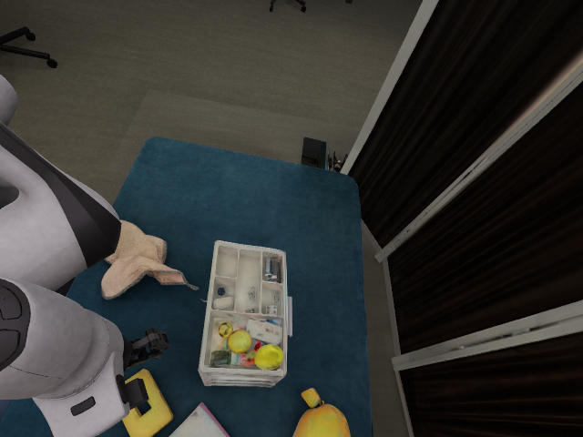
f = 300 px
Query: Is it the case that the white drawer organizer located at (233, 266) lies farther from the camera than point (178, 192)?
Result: no
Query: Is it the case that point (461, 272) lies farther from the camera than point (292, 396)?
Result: yes
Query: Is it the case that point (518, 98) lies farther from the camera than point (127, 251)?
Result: yes
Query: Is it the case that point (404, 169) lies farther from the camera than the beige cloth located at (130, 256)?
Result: yes
